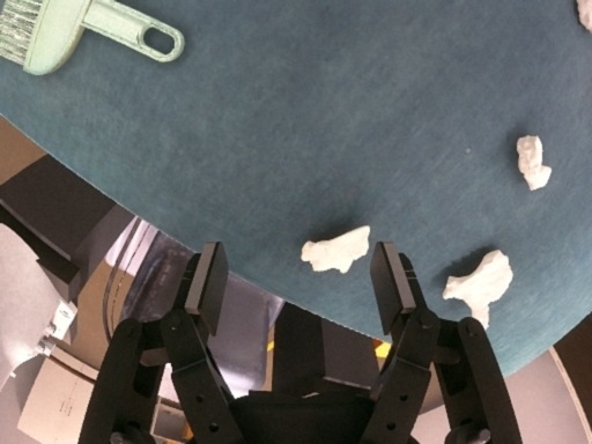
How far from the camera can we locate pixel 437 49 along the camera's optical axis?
0.390ft

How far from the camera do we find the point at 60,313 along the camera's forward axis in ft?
0.744

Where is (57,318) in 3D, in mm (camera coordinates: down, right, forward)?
(127, -314, 235)

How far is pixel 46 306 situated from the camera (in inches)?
7.42

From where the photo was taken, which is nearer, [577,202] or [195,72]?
[195,72]

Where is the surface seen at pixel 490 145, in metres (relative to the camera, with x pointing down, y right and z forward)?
(-0.055, 0.140, 0.151)

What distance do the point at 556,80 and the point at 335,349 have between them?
44.2cm

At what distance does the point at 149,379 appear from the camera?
0.079 meters

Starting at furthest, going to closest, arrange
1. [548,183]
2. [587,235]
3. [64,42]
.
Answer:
[587,235], [548,183], [64,42]

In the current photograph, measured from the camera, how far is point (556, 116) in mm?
131

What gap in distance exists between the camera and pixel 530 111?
133mm

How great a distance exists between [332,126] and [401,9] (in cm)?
8.4

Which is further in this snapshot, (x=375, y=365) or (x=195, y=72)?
(x=375, y=365)

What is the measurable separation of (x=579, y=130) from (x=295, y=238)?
283 millimetres

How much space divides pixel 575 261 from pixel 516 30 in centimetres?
33.7

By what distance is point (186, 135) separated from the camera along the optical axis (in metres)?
0.150

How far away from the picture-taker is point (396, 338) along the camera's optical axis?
91 millimetres
